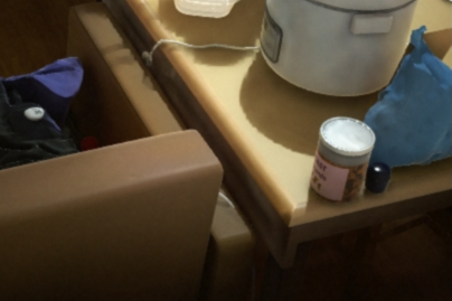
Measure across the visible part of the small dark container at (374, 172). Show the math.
Real size: about 5.3 cm
Edges: (372, 192), (382, 162)
Size in pixels = sqrt((382 - 372)^2 + (192 - 162)^2) = 32 px
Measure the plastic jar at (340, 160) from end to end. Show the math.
Real size: about 13.9 cm
Edges: (330, 202), (351, 118)
Size in pixels = sqrt((351 - 330)^2 + (202 - 118)^2) = 87 px
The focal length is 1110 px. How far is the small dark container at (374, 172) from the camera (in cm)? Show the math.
Distance from the camera = focal length * real size / size in pixels = 1110 * 5.3 / 32 = 183.8 cm
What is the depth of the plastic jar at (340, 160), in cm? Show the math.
Distance from the camera = focal length * real size / size in pixels = 1110 * 13.9 / 87 = 177.3 cm
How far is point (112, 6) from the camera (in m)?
2.404
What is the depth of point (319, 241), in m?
2.854
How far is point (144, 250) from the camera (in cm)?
177.5
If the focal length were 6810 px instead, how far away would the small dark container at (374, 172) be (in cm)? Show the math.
Distance from the camera = focal length * real size / size in pixels = 6810 * 5.3 / 32 = 1127.9 cm
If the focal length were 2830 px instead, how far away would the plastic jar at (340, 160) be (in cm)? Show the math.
Distance from the camera = focal length * real size / size in pixels = 2830 * 13.9 / 87 = 452.1 cm
